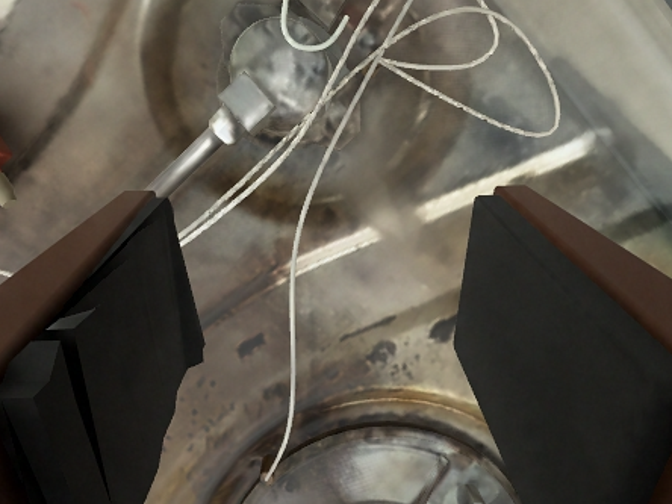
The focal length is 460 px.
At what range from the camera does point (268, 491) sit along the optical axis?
0.578 feet

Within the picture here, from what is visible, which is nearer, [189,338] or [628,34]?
[189,338]

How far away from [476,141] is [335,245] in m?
0.061

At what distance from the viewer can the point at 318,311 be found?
170mm

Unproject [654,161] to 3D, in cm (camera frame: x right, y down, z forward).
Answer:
(11.0, -3.2, 16.3)

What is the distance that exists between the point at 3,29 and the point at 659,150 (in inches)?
8.70

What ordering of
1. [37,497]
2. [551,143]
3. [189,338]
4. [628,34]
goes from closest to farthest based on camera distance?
[37,497] < [189,338] < [628,34] < [551,143]

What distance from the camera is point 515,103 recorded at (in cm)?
16.2

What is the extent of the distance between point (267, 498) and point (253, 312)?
73 mm

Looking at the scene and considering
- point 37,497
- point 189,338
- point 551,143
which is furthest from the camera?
point 551,143

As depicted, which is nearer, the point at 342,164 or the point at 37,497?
the point at 37,497

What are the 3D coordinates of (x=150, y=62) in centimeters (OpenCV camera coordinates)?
(-6.2, -6.3, 14.8)

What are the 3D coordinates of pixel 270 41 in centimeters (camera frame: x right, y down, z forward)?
(-2.0, -6.2, 13.2)

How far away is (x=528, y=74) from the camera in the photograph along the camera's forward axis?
0.528 ft

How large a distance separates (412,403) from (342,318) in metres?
0.045

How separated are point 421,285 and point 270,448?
0.283 ft

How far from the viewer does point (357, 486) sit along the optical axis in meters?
0.179

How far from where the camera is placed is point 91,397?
0.120 feet

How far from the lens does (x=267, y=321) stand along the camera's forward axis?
16.8 centimetres

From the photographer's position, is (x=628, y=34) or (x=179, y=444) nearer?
(x=628, y=34)

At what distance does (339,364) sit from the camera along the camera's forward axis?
0.170 metres

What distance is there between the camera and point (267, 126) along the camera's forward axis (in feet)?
0.486

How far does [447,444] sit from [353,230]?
0.091 m
